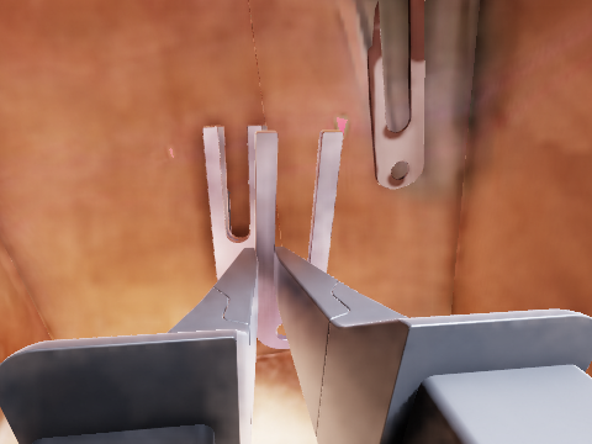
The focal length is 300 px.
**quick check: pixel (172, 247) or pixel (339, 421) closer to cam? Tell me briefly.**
Pixel (339, 421) is closest.

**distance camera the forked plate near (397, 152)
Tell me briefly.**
The forked plate near (397, 152) sits about 16.0 cm away.

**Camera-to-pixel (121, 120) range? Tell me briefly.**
Its depth is about 12.2 cm.

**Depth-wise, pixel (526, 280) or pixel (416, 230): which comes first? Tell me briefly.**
Pixel (526, 280), it seems.

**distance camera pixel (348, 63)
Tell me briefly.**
Around 13.7 cm.

